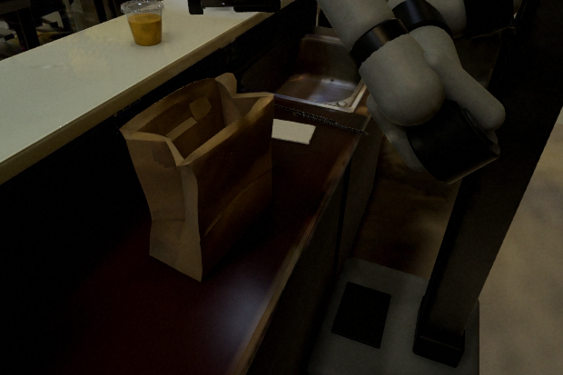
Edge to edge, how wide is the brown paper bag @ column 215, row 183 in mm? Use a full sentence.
Edge to edge, the brown paper bag @ column 215, row 183 spans 226 mm.
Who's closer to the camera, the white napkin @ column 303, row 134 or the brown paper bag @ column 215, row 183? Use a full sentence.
Comparing the white napkin @ column 303, row 134 with the brown paper bag @ column 215, row 183, the nearer to the camera is the brown paper bag.
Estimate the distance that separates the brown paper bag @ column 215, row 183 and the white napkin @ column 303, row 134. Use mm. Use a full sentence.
In the real scene, the brown paper bag @ column 215, row 183 and the white napkin @ column 303, row 134 are separated by 475 mm, point to point.
